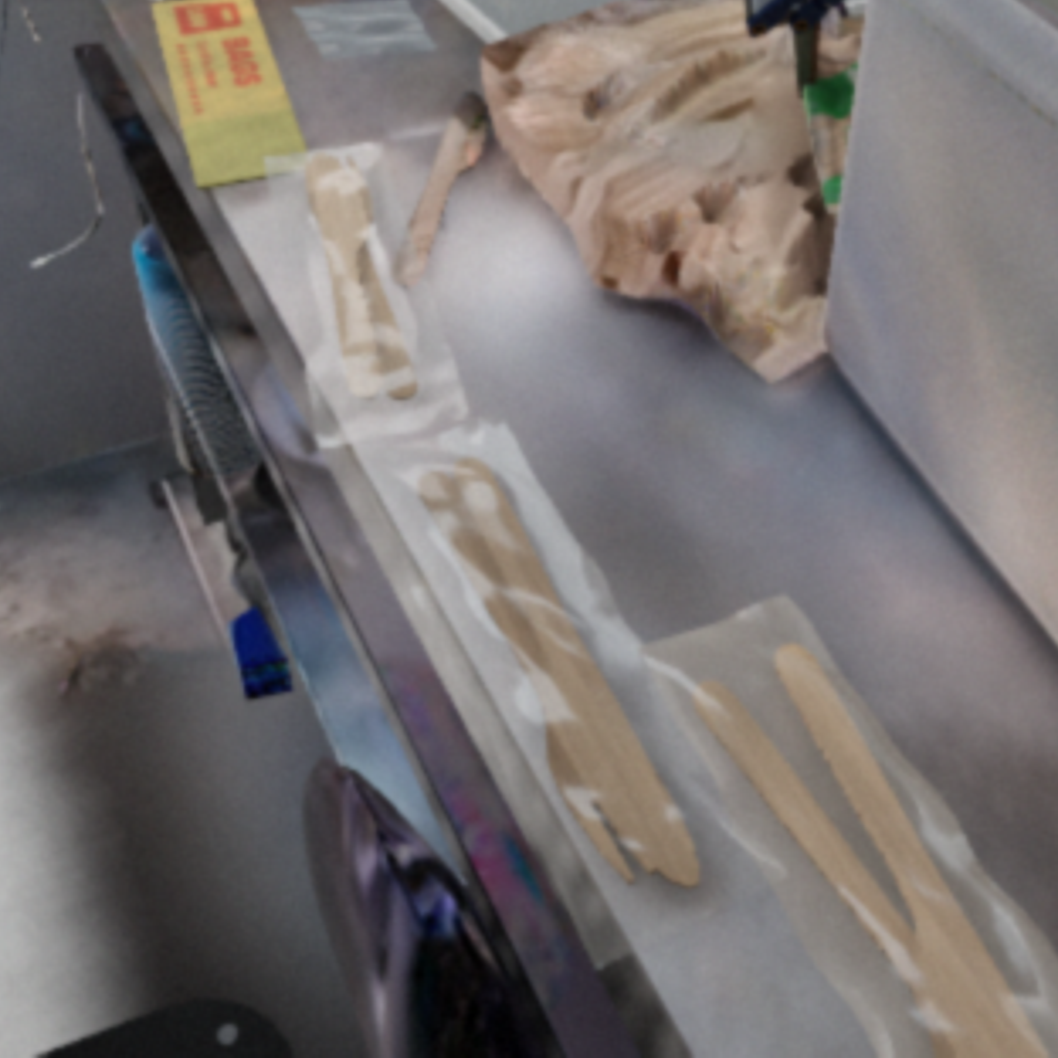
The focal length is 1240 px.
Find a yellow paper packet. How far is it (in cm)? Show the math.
Location: (198, 45)
Edge pixels: (176, 100), (277, 74)
Size in pixels = sqrt((277 - 176)^2 + (100 - 74)^2) = 104 px
Physical size: about 5.2 cm
Distance = focal length * physical size / size in pixels = 1240 * 5.2 / 104 = 62.0 cm
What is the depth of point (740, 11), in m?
0.66
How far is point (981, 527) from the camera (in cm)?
40.7
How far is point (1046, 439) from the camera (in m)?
0.36
